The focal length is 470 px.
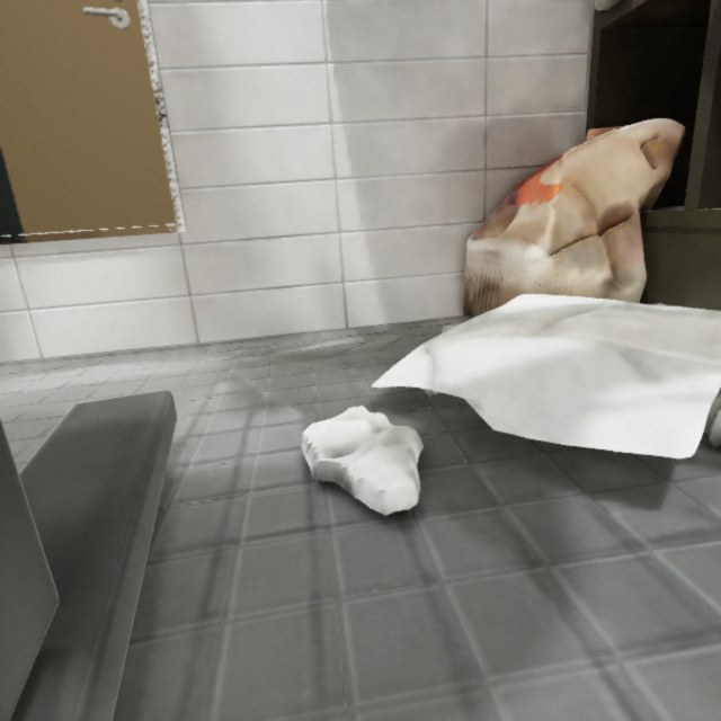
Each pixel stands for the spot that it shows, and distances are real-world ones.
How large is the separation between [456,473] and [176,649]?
7.25 inches

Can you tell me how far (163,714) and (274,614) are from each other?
5.3cm

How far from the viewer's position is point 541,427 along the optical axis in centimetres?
28.9

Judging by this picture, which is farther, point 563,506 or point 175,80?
point 175,80

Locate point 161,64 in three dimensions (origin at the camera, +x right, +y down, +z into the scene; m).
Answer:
(-0.260, -0.387, 0.609)

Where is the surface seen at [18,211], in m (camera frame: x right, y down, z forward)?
(-0.460, -0.201, 0.627)

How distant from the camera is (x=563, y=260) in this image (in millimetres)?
579

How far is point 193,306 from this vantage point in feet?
2.31

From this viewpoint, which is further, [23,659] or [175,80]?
[175,80]

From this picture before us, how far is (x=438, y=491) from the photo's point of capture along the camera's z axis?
0.942ft

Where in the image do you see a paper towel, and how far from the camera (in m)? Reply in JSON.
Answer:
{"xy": [607, 353], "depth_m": 0.345}

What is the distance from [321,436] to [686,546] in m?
0.22

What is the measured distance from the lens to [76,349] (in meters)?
0.70

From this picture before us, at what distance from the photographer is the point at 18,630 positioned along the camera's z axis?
0.12 m

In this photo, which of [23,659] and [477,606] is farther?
[477,606]

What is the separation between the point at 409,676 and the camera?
17.4 cm

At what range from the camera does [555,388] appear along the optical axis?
0.32 metres

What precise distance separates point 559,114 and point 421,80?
0.21 meters
